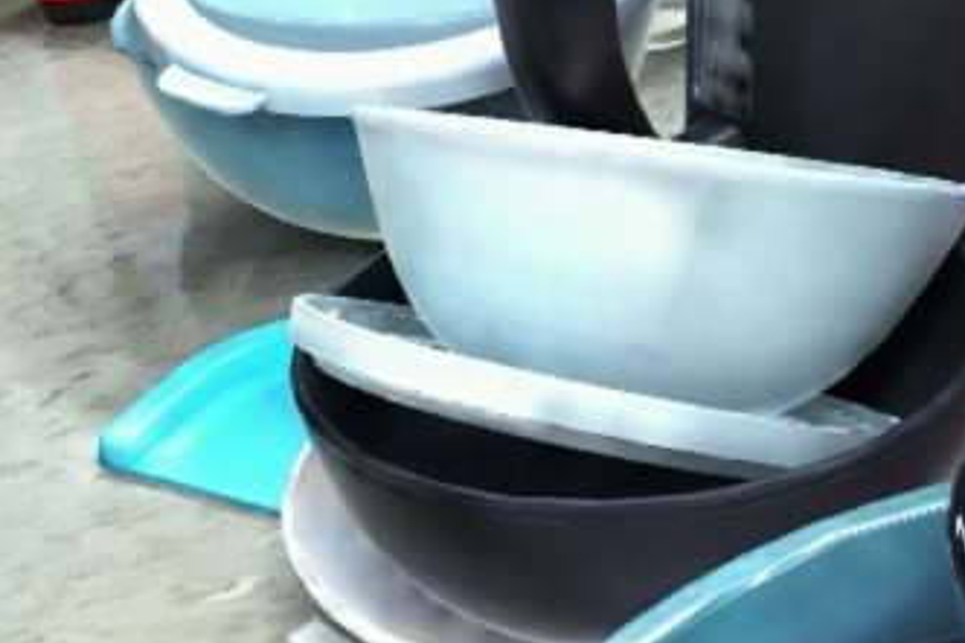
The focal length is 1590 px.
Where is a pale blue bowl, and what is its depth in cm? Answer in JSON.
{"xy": [632, 289], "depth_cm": 33.7}
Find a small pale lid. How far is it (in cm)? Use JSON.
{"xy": [571, 420], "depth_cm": 32.2}
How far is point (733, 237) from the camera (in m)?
0.327
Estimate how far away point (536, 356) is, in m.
0.361
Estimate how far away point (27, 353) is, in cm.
61.6
